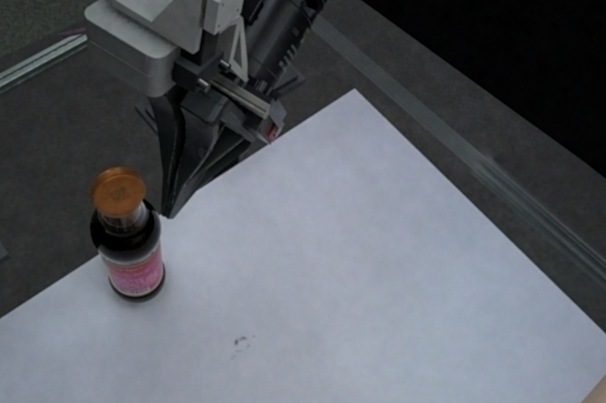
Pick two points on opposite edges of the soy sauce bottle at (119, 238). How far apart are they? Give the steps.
True size ~ 6.3 cm
Opposite edges: (95, 248), (160, 222)
Size in the image = sqrt((160 - 95)**2 + (248 - 222)**2) = 70 px
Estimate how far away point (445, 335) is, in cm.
66.4
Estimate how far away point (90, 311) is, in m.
0.63
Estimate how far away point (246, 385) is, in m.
0.61
